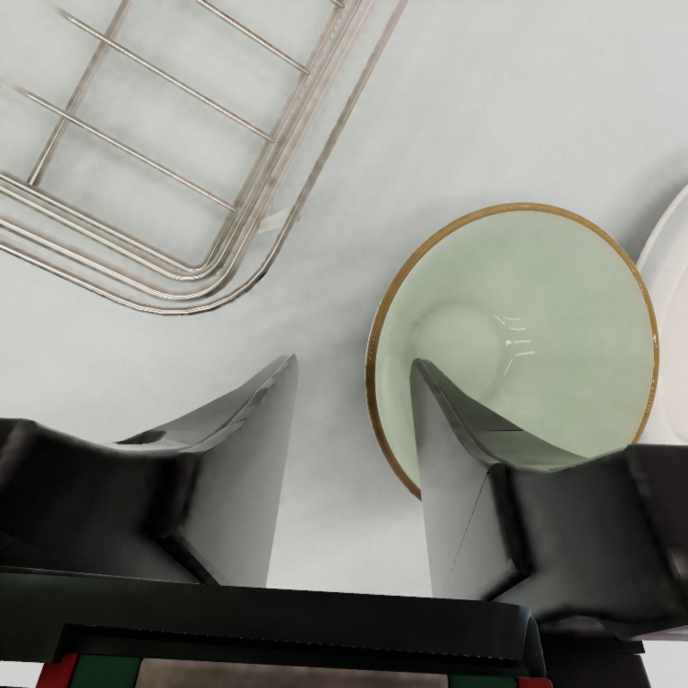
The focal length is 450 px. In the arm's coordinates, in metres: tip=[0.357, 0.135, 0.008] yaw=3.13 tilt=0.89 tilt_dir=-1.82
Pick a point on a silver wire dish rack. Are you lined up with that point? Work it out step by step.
Silver wire dish rack: at (230, 232)
Where the gripper would land, going straight down: (317, 339)
Offset right in the picture ≈ -0.039 m
Offset up in the picture ≈ 0.038 m
Picture right, in the arm's axes = (cos(yaw), sin(yaw)) = (cos(3.13), sin(3.13)) = (-1.000, 0.012)
Picture up, in the arm's axes = (-sin(yaw), cos(yaw)) = (-0.012, -1.000)
Move = offset right · picture right + offset up · picture up = -0.039 · (-1.000, 0.012) + 0.038 · (-0.012, -1.000) = (0.039, -0.038) m
Goal = tip + move = (0.357, 0.135) + (0.039, -0.038) = (0.396, 0.097) m
Length of the move = √(0.039² + (-0.038)²) = 0.054 m
Lined up (within 0.02 m)? 0.054 ≥ 0.02, so no
